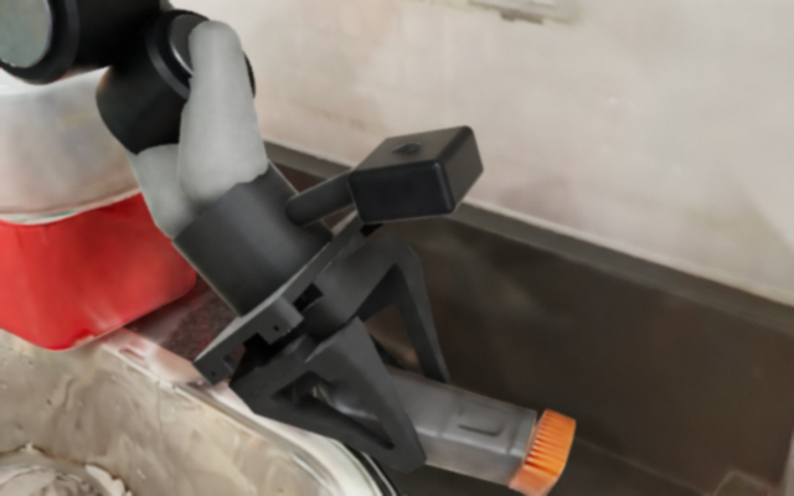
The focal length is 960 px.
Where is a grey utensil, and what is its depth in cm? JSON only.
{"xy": [515, 447], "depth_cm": 41.5}
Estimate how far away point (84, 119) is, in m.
0.516
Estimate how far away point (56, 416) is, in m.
0.652
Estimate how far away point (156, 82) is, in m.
0.412
